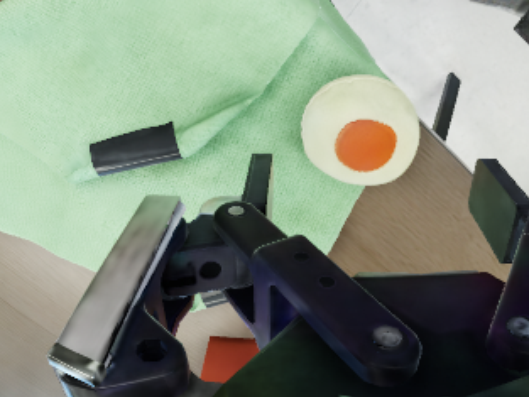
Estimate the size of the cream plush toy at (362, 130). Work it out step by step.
Real span ≈ 5.3 cm
Endpoints: (302, 130), (419, 130)
Apparent span = 419 - 302 = 117 px
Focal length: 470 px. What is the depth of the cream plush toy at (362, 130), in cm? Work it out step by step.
Depth = focal length × real span / apparent span = 470 × 5.3 / 117 = 21.3 cm
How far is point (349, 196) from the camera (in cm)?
25.3
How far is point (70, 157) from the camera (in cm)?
24.1
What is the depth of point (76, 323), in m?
0.075
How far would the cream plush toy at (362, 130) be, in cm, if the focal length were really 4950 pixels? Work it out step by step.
Depth = focal length × real span / apparent span = 4950 × 5.3 / 117 = 224.2 cm
